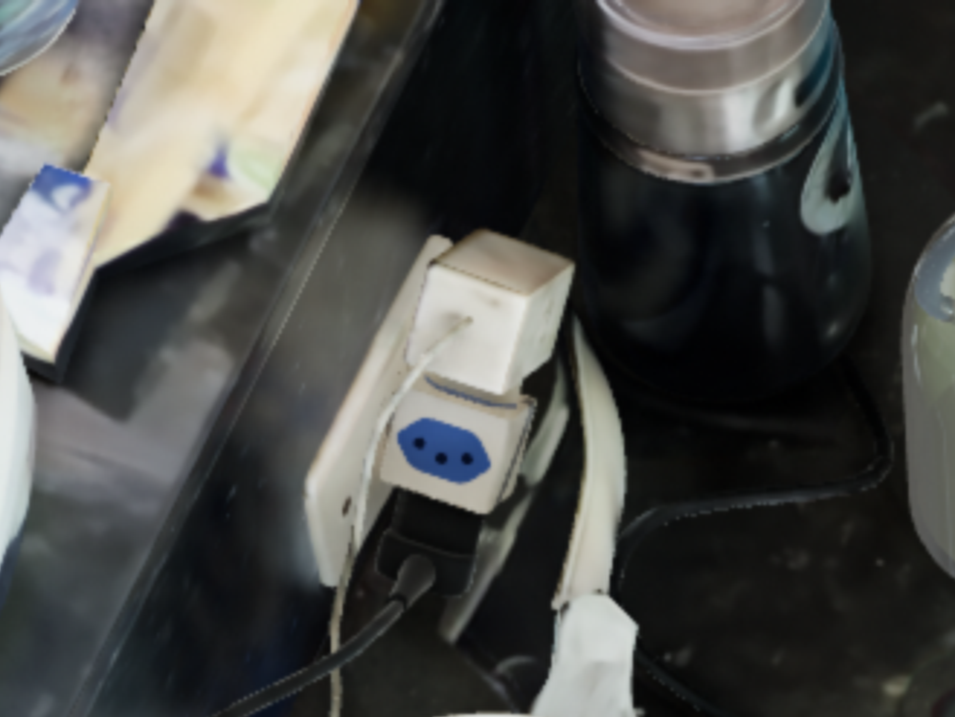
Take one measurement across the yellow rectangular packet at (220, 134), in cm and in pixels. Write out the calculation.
Actual size ≈ 6.8 cm
Opposite edges: (116, 92), (294, 165)
Apparent size = √((294 − 116)² + (165 − 92)²) = 192 px
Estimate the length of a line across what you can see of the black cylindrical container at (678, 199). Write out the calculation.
Actual size ≈ 10.7 cm
Opposite edges: (578, 202), (861, 194)
Apparent size = √((861 − 578)² + (202 − 194)²) = 283 px
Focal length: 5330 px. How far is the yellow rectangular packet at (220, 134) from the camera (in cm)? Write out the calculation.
Distance from the camera = focal length × actual size / apparent size = 5330 × 6.8 / 192 = 188.8 cm
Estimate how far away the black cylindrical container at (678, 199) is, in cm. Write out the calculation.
Distance from the camera = focal length × actual size / apparent size = 5330 × 10.7 / 283 = 201.5 cm
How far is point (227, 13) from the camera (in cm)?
187.0
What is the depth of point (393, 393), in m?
1.98
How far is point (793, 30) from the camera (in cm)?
188.3
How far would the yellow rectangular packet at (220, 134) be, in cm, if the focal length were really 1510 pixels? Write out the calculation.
Distance from the camera = focal length × actual size / apparent size = 1510 × 6.8 / 192 = 53.5 cm
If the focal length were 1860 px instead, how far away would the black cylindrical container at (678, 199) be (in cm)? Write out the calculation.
Distance from the camera = focal length × actual size / apparent size = 1860 × 10.7 / 283 = 70.3 cm
